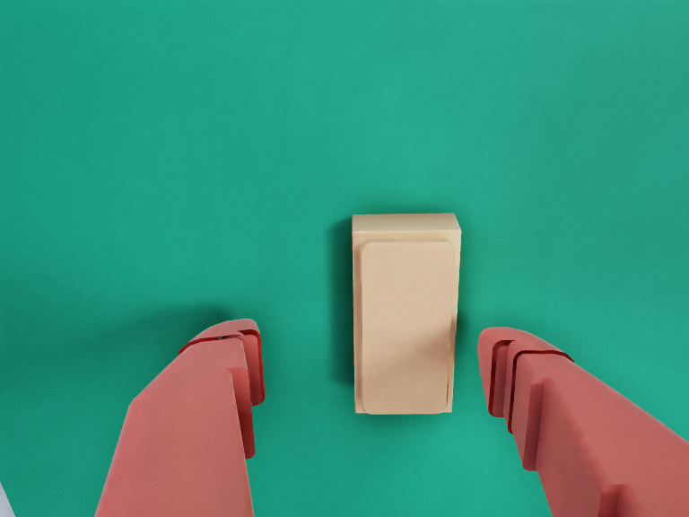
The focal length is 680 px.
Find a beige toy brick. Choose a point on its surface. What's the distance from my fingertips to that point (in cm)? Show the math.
Where the fingertips would meet: pixel (371, 343), depth ≈ 10.1 cm
Beige toy brick: pixel (423, 262), depth ≈ 9.7 cm
Forward = object depth - fingertip depth = 9.7 - 10.1 = -0.4 cm
Right of the fingertips ≈ 0.7 cm
Down from the fingertips ≈ -1.2 cm
Straight-line distance = √(forward² + right² + down²) = √((-0.4)² + 0.7² + (-1.2)²) = 1.4 cm
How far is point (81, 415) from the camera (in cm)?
12.0
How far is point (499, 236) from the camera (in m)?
0.11
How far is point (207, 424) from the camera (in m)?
0.07
